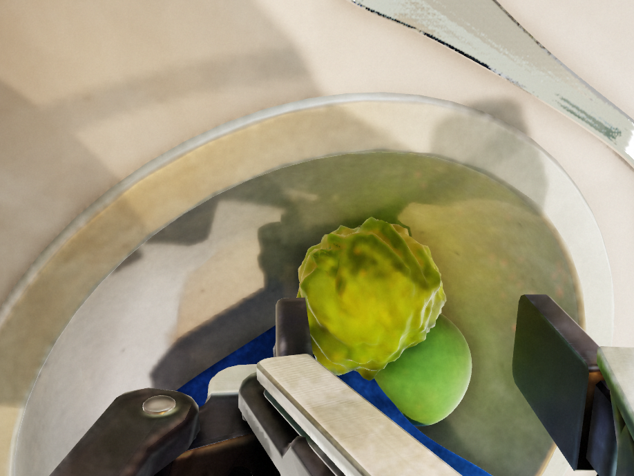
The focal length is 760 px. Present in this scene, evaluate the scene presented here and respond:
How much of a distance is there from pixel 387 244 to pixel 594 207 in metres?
0.052

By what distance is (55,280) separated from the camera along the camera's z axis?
0.137 metres

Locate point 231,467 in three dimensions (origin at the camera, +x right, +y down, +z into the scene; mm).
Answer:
(-13, 36, 118)

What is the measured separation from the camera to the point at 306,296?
0.203 m

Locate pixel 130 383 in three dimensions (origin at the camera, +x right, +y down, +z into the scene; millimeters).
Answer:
(-53, 42, 217)

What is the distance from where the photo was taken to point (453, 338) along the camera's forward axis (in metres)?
0.218

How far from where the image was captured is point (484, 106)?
161 millimetres

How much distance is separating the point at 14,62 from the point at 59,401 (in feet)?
0.324

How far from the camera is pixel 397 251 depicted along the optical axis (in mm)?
202

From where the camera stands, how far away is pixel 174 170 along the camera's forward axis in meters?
0.137

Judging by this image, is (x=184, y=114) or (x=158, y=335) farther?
(x=158, y=335)

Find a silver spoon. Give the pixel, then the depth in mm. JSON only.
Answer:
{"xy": [433, 8], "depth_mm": 144}

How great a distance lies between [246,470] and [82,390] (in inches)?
3.75

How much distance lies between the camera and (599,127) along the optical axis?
0.166 meters

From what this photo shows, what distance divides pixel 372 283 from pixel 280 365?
77mm

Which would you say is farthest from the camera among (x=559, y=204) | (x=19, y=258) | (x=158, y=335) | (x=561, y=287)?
(x=158, y=335)

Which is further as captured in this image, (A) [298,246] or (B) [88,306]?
(A) [298,246]

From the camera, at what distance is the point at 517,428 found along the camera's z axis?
22.5 cm
